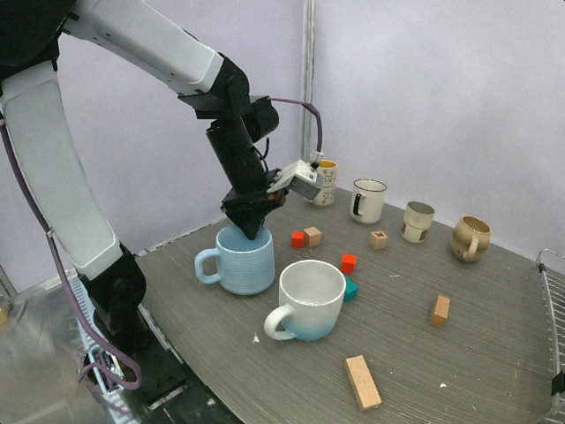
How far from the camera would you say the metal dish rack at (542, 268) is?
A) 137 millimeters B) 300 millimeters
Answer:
B
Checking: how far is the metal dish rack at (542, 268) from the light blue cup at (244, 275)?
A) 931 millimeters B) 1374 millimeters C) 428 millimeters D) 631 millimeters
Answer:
D
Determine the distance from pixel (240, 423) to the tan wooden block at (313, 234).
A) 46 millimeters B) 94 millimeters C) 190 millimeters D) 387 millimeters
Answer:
D
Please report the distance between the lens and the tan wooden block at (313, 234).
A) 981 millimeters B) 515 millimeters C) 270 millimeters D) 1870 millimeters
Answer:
B
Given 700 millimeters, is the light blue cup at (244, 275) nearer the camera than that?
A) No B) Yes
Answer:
B
